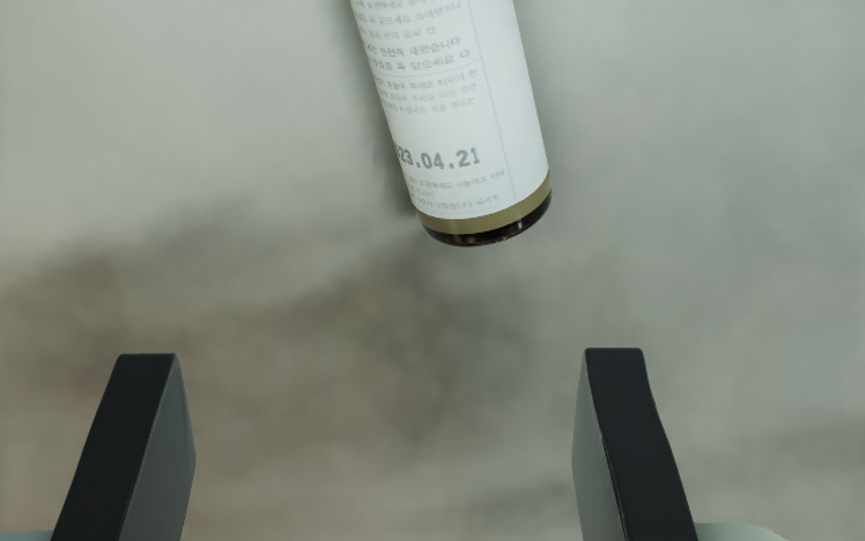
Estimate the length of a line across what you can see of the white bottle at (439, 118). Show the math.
Actual size ≈ 2.3 cm
Opposite edges: (389, 129), (533, 98)
Apparent size = √((533 − 389)² + (129 − 98)²) = 147 px
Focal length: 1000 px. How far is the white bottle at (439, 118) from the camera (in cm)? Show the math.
Distance from the camera = focal length × actual size / apparent size = 1000 × 2.3 / 147 = 15.6 cm
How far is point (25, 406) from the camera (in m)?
0.215
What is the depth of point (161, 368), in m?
0.122
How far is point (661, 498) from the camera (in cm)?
10.5
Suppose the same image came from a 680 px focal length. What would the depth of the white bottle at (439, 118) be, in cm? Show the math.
Distance from the camera = focal length × actual size / apparent size = 680 × 2.3 / 147 = 10.6 cm
